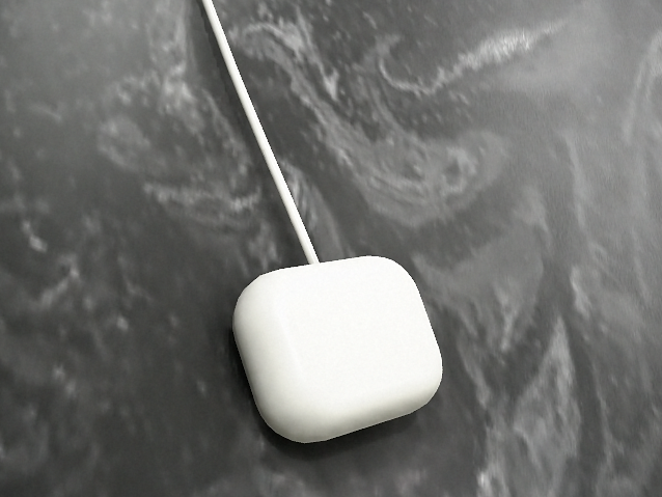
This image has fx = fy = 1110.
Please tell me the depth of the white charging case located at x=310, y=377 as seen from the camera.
0.264 m
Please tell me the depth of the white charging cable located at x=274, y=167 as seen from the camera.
0.300 m
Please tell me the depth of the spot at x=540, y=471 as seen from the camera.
0.342 m
